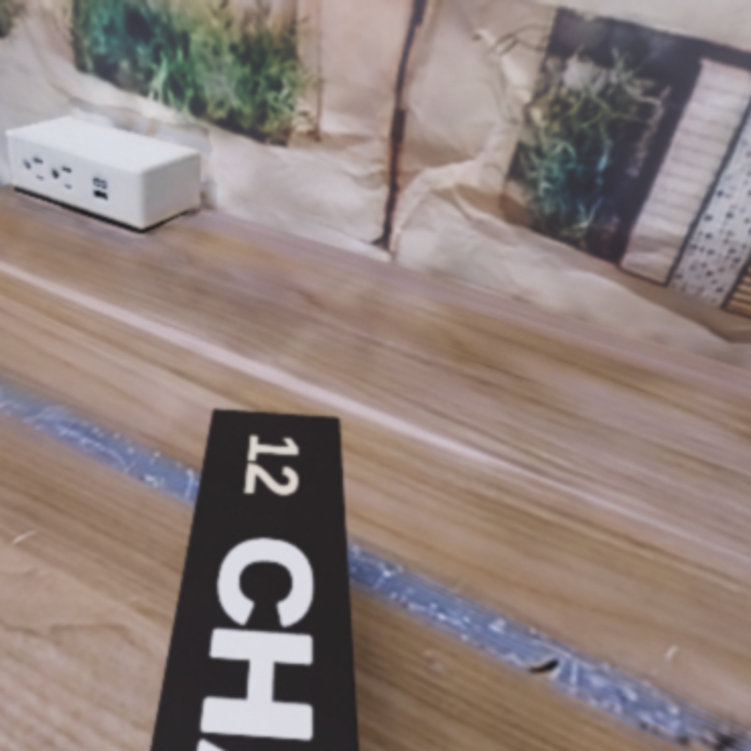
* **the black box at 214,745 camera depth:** 6.3 inches.
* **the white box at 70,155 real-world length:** 6.2 inches.
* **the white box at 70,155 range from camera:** 22.6 inches.
